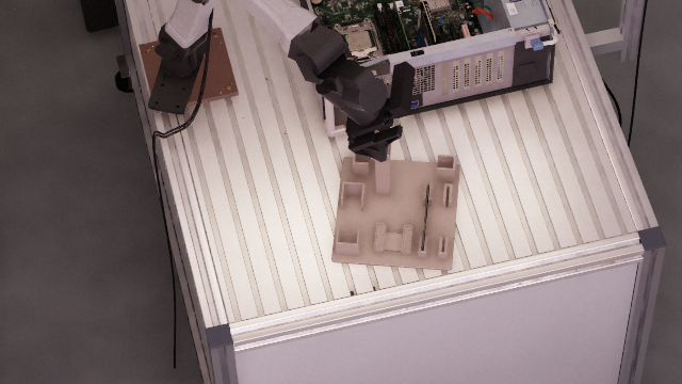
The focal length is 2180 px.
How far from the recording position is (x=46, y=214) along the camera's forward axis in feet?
15.73

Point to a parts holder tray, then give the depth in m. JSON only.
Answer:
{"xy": [374, 227], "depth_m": 3.773}

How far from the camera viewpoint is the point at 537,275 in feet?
12.22

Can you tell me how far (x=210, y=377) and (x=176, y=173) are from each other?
67.3 centimetres

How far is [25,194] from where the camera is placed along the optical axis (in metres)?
4.83

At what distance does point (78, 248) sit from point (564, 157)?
1328mm

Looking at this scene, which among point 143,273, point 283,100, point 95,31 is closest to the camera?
point 283,100

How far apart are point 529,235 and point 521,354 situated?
1.007 feet

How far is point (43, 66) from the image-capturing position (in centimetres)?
502.9

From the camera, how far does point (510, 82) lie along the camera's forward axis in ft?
12.79

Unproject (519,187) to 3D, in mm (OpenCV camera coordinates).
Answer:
(312, -8, 3818)

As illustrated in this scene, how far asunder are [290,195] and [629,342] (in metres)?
0.70

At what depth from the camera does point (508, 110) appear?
12.855ft

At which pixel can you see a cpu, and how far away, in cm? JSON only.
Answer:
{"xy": [361, 42], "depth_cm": 395.9}

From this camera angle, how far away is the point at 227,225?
3.79m

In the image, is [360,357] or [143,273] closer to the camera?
[360,357]

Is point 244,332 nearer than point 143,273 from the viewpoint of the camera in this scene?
Yes

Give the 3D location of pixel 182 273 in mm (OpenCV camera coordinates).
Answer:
(-328, 169, 4524)

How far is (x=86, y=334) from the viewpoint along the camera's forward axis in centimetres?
462.0
